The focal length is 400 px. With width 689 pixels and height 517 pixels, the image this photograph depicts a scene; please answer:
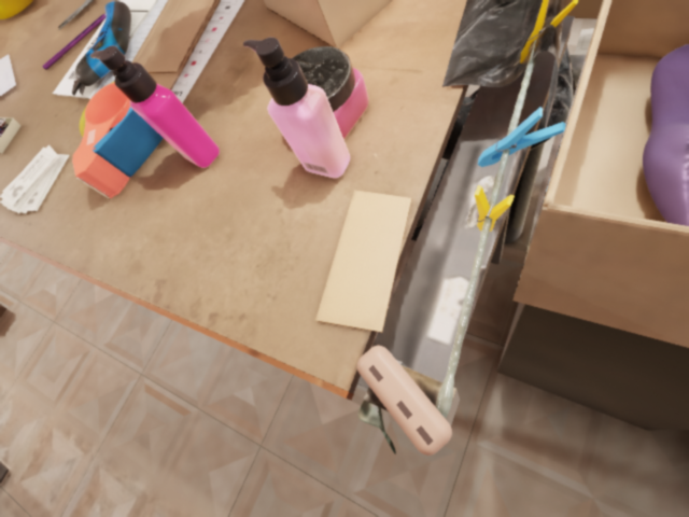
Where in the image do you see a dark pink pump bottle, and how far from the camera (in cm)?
[179,123], 45.8 cm

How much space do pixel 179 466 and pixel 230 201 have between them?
3.967 feet

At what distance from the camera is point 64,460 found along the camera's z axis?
4.779 ft

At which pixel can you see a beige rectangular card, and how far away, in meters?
(370, 247), 0.404 meters

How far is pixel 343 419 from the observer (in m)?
1.236

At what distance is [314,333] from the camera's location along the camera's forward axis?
1.273 ft

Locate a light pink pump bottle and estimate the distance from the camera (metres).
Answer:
(312, 149), 0.410 metres

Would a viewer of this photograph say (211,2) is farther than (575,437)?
No

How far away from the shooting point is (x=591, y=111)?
0.574 meters

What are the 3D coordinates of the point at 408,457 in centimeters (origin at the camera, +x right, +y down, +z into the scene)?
(18.5, 57.5, 114.5)

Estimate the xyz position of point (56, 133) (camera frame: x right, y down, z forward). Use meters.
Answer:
(-0.478, -0.208, 0.656)

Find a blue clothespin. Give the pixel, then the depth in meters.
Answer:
[490,156], 0.391 meters

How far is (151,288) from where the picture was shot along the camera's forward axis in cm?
46.9

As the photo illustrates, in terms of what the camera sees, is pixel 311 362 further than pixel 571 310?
No

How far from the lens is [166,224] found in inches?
19.80

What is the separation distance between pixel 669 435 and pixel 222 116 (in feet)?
4.151

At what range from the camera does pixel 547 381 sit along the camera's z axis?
984 millimetres

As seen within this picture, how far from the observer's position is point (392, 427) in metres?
1.189

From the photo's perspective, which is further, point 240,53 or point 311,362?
point 240,53

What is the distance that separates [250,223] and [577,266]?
0.344 metres

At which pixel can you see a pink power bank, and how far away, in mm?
[384,377], 307 mm

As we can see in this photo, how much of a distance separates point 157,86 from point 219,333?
28.0 centimetres
